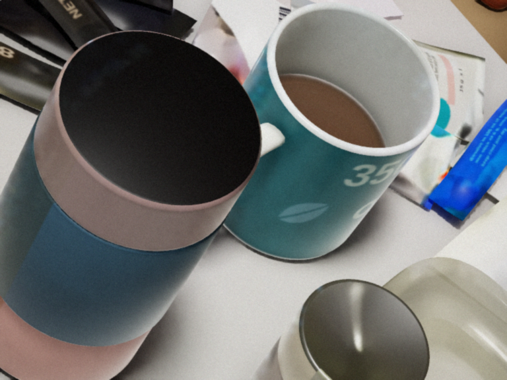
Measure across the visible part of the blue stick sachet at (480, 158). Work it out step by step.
Physical span ≈ 2.1 cm
Edge pixels: (467, 148), (500, 173)
Span in pixels = √((500 - 467)² + (173 - 148)²) = 41 px
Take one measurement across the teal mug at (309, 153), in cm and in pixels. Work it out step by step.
Physical span ≈ 11.9 cm
Edge pixels: (255, 250), (387, 19)
Span in pixels = √((387 - 255)² + (250 - 19)²) = 266 px
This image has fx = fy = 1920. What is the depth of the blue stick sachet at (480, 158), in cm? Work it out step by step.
Depth = focal length · physical span / span in pixels = 1920 · 2.1 / 41 = 98.3 cm
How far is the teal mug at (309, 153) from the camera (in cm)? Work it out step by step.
Depth = focal length · physical span / span in pixels = 1920 · 11.9 / 266 = 85.9 cm
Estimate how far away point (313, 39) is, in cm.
86.5
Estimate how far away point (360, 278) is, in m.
0.889
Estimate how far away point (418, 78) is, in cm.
85.3
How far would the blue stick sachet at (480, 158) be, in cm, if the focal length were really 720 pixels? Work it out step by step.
Depth = focal length · physical span / span in pixels = 720 · 2.1 / 41 = 36.9 cm
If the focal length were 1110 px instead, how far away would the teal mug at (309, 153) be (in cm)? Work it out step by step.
Depth = focal length · physical span / span in pixels = 1110 · 11.9 / 266 = 49.7 cm
